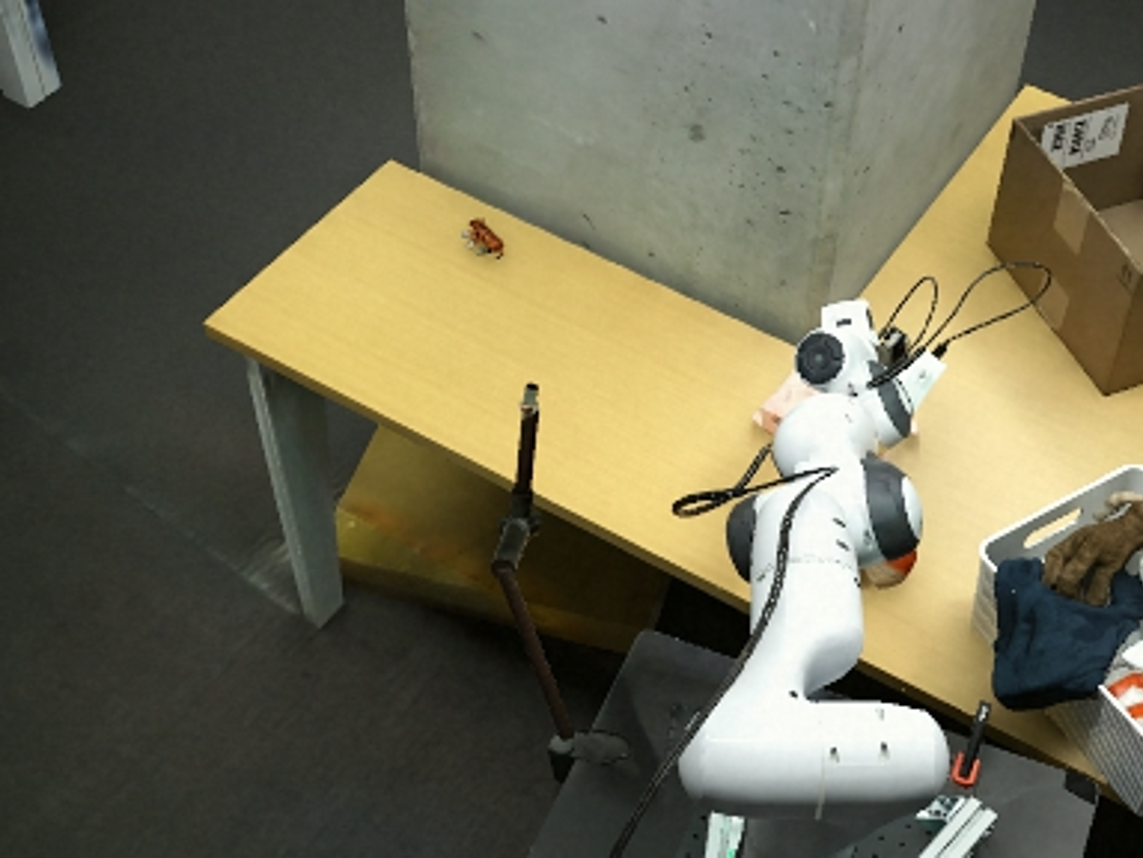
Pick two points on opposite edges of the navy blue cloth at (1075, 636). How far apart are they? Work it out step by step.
Real size ≈ 16.3 cm
Edges: (997, 633), (1127, 638)
Size in the image = sqrt((1127 - 997)^2 + (638 - 633)^2) = 130 px
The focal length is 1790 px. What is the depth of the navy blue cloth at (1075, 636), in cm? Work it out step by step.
Depth = focal length * real size / size in the image = 1790 * 16.3 / 130 = 224.4 cm
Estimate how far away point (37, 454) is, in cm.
344.5
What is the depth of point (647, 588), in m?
3.233
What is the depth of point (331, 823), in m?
2.980
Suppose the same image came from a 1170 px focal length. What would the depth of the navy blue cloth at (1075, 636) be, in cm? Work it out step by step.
Depth = focal length * real size / size in the image = 1170 * 16.3 / 130 = 146.7 cm
